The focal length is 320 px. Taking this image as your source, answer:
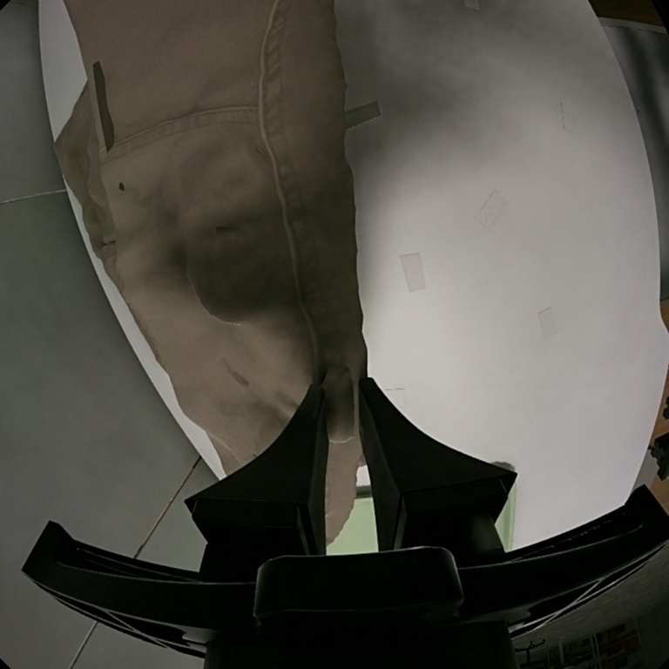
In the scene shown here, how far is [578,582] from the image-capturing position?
0.030 metres

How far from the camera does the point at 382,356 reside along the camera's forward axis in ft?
0.905

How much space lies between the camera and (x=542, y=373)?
0.836 ft

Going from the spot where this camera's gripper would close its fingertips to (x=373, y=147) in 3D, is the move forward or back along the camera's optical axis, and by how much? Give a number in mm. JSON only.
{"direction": "forward", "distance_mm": 84}

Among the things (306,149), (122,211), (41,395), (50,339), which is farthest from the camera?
(50,339)

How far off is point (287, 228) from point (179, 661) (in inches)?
18.84

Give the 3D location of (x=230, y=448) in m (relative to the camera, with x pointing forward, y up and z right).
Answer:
(0.145, -0.056, -0.051)

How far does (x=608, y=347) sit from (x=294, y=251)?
12.21 inches

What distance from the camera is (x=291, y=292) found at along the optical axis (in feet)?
0.343

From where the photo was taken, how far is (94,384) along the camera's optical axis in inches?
11.12

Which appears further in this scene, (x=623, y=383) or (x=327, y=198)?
(x=623, y=383)

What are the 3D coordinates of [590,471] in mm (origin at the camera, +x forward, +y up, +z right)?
(295, -177, 331)

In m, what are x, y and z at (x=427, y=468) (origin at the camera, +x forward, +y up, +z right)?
(0.058, -0.026, 0.018)

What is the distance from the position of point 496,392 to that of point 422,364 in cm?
8.0

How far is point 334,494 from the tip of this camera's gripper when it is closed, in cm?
6.7

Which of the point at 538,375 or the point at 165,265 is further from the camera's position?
the point at 538,375

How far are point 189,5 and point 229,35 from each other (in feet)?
0.101

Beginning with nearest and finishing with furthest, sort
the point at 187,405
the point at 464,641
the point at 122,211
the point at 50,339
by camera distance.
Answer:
the point at 464,641, the point at 122,211, the point at 187,405, the point at 50,339

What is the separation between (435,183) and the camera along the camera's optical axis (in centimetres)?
20.9

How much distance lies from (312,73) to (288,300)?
0.243ft

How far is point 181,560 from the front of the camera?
299 millimetres

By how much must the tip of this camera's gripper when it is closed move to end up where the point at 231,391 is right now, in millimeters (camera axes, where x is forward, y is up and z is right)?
(14, -2, -49)

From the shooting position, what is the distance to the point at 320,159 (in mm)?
84

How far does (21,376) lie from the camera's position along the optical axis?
20.0cm

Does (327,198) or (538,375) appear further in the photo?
(538,375)

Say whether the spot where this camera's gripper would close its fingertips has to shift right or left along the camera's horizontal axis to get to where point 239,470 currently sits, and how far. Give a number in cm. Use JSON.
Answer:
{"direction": "left", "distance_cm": 2.3}

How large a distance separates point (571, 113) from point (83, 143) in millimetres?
463
